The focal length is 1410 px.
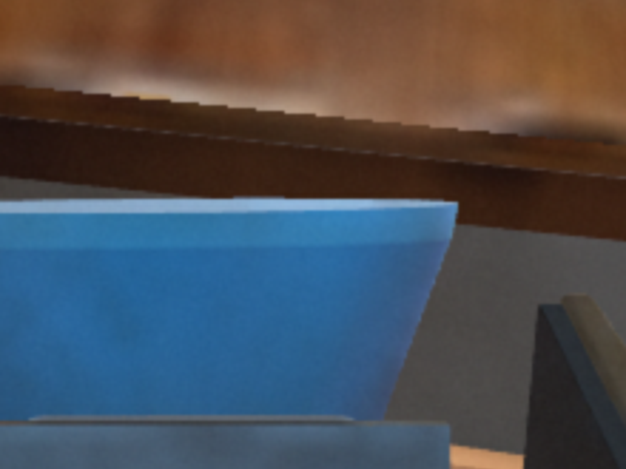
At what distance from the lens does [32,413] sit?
0.584 ft

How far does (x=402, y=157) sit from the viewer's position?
66.1cm

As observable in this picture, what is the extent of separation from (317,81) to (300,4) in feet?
0.166

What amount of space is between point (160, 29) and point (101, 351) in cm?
49.7

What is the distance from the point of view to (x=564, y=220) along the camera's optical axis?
2.255ft

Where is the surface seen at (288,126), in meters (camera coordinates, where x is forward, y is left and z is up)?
(0.627, 0.011, 0.048)

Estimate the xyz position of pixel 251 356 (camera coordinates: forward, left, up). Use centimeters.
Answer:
(17.3, 0.8, -1.5)

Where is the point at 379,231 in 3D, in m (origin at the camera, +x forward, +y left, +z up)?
(0.162, -0.008, 0.000)

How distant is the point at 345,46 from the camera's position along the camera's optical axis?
0.653 meters

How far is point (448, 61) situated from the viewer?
2.135 ft

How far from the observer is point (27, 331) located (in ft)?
0.554

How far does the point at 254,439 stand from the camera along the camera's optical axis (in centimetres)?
7.2

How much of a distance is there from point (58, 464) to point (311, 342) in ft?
0.336

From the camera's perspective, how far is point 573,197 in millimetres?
673

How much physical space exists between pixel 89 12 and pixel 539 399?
507mm

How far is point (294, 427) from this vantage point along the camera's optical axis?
0.238 feet
